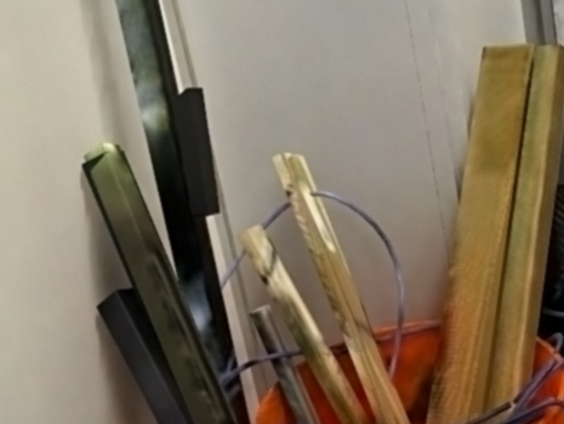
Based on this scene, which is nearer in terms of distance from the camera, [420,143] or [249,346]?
[420,143]

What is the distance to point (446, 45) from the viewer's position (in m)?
1.126

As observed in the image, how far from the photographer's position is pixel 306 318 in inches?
43.83

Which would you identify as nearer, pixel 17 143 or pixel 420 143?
pixel 17 143

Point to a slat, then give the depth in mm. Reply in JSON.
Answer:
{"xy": [508, 362], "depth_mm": 1039}

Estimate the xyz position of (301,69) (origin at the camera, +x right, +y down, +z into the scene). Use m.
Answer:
(0.022, -0.152, 1.158)

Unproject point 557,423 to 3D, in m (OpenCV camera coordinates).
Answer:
(0.251, 0.193, 0.950)

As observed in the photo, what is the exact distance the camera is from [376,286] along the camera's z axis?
1218 mm

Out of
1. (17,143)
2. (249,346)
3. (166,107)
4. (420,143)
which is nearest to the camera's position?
(17,143)

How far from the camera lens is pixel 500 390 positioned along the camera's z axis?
1.039 meters

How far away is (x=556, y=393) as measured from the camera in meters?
1.028

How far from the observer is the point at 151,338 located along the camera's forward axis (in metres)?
0.968

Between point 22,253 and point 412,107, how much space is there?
44.3cm

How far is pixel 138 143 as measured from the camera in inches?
43.24

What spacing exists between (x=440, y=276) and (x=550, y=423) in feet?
0.978

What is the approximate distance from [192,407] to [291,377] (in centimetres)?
19.7

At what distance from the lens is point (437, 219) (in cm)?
116.6

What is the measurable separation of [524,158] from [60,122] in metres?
0.458
